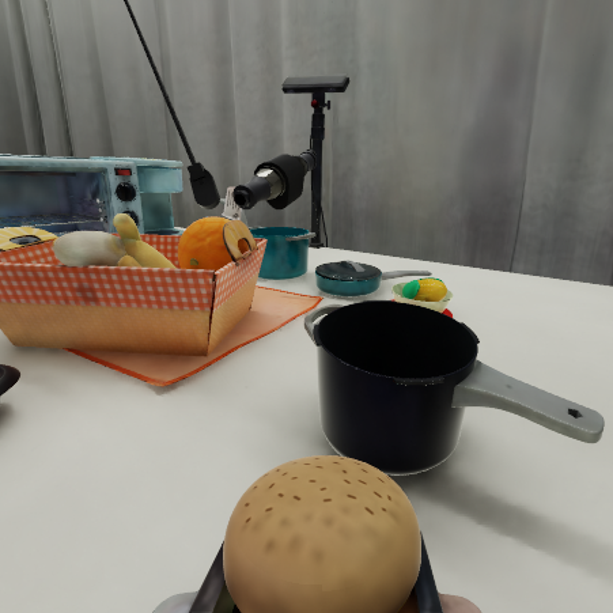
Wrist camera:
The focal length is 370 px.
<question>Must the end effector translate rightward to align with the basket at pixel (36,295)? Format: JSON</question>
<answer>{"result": false}</answer>
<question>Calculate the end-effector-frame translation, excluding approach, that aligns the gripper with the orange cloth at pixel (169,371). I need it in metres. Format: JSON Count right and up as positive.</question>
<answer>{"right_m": -0.168, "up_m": 0.009}</answer>
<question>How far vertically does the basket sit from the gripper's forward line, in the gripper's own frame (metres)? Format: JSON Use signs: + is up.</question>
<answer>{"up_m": 0.082}</answer>
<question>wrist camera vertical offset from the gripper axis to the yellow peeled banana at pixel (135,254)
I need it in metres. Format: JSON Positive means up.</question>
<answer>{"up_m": 0.123}</answer>
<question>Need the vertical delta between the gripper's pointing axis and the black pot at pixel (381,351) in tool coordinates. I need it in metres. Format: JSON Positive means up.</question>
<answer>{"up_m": 0.035}</answer>
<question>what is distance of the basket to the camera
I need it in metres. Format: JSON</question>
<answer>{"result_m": 0.370}</answer>
